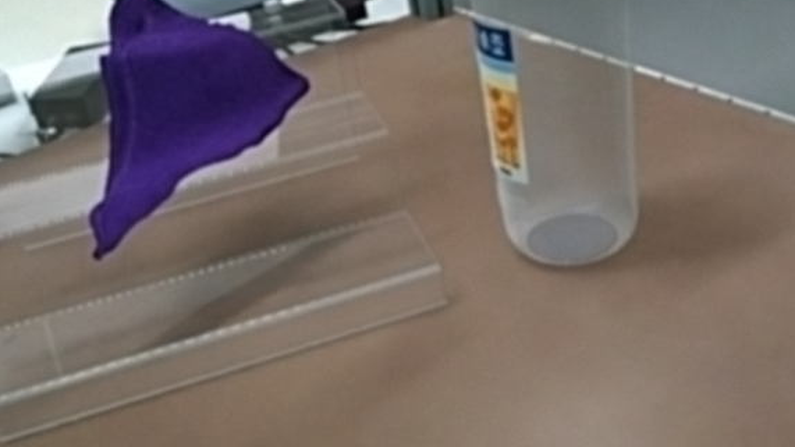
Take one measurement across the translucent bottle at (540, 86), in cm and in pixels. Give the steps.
True size ≈ 9.1 cm
Endpoints: (483, 93), (632, 77)
Apparent size = sqrt((632 - 483)^2 + (93 - 77)^2) = 150 px
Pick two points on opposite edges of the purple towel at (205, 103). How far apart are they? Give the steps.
True size ≈ 12.5 cm
Endpoints: (107, 98), (289, 109)
Apparent size = sqrt((289 - 107)^2 + (109 - 98)^2) = 182 px
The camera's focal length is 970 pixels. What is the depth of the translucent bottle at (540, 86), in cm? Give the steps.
Depth = focal length * true size / apparent size = 970 * 9.1 / 150 = 58.8 cm
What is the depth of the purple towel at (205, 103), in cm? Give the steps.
Depth = focal length * true size / apparent size = 970 * 12.5 / 182 = 66.6 cm
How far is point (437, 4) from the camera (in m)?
1.14
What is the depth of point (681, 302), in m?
0.60
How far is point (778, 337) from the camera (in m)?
0.55
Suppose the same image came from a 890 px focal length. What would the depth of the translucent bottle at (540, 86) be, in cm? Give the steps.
Depth = focal length * true size / apparent size = 890 * 9.1 / 150 = 54.0 cm
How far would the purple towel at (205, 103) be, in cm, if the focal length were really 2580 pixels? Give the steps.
Depth = focal length * true size / apparent size = 2580 * 12.5 / 182 = 177.2 cm
